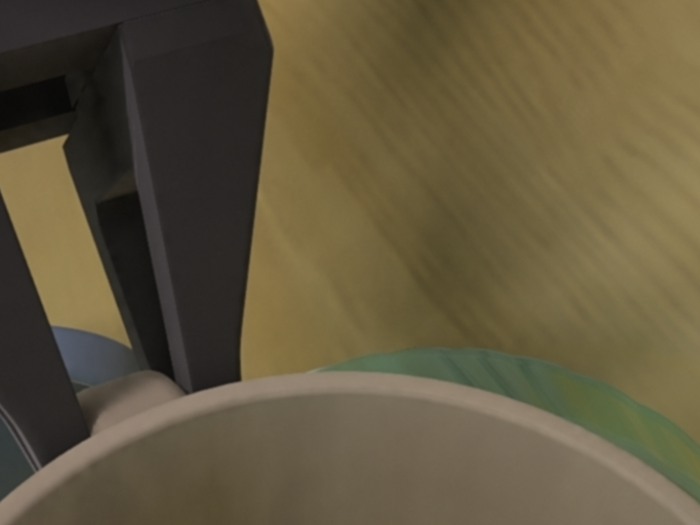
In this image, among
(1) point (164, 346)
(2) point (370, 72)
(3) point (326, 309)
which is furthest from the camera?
(2) point (370, 72)

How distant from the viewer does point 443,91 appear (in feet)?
1.236

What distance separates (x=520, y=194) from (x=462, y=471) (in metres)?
0.216

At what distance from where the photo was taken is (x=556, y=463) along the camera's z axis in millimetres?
123

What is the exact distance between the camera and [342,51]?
0.415 meters

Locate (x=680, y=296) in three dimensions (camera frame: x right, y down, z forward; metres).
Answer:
(0.086, 0.009, 0.293)

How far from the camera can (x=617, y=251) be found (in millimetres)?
310

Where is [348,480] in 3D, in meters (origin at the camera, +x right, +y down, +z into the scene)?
(0.000, 0.026, 0.134)

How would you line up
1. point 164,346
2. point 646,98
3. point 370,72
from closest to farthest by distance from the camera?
point 164,346 < point 646,98 < point 370,72

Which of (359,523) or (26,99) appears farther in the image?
(26,99)

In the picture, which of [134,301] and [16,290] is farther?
[134,301]

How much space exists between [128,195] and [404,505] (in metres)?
0.077

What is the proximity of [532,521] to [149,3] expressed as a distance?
0.255 feet

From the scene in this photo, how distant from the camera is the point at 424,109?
377 millimetres

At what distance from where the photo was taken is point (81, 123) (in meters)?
0.176

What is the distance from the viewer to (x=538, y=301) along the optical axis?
0.315 meters

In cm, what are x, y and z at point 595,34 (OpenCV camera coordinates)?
(7.7, -7.1, 35.5)

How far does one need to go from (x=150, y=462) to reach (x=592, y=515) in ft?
0.161

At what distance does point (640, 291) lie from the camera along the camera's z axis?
0.300 metres

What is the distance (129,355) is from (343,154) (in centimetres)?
12.0

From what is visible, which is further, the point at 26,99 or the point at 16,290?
the point at 26,99

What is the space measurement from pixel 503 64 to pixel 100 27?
250mm

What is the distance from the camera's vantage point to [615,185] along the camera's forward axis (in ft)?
1.055
